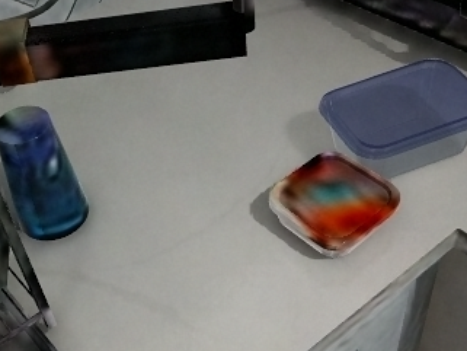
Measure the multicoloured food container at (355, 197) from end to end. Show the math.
Actual size ~ 10.5 cm
Endpoints: (294, 233), (372, 170)
Size in the image = sqrt((372 - 294)**2 + (233 - 170)**2) = 100 px
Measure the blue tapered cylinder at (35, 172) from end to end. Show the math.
Actual size ~ 15.0 cm
Endpoints: (9, 110), (64, 237)
Size in the image = sqrt((64 - 9)**2 + (237 - 110)**2) = 138 px
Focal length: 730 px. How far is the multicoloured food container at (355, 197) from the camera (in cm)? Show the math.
Distance from the camera = focal length * actual size / size in the image = 730 * 10.5 / 100 = 76.7 cm
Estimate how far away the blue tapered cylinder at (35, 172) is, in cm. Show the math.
Distance from the camera = focal length * actual size / size in the image = 730 * 15.0 / 138 = 79.3 cm
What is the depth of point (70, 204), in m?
0.780
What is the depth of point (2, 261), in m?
0.688
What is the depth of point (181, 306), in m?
0.715
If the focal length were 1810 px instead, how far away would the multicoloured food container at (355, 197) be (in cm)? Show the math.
Distance from the camera = focal length * actual size / size in the image = 1810 * 10.5 / 100 = 190.1 cm
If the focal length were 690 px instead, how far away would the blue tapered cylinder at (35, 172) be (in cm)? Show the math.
Distance from the camera = focal length * actual size / size in the image = 690 * 15.0 / 138 = 75.0 cm
